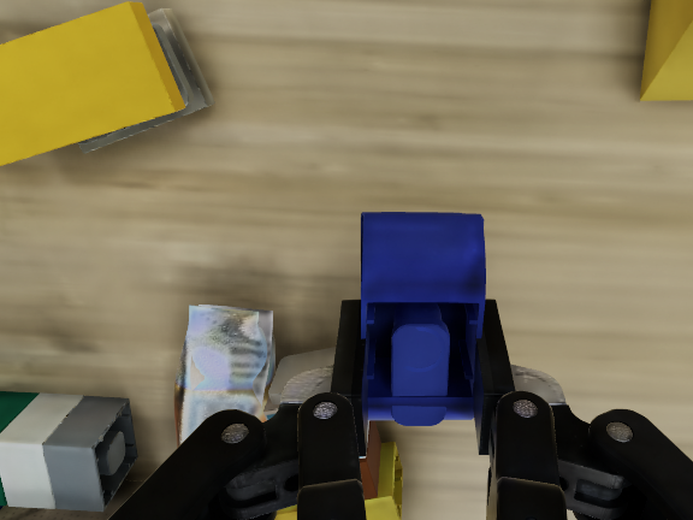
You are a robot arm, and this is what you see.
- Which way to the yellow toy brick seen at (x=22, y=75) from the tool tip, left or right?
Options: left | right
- left
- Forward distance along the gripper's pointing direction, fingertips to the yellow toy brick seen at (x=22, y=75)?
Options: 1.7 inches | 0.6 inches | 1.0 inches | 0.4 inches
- 1.7 inches
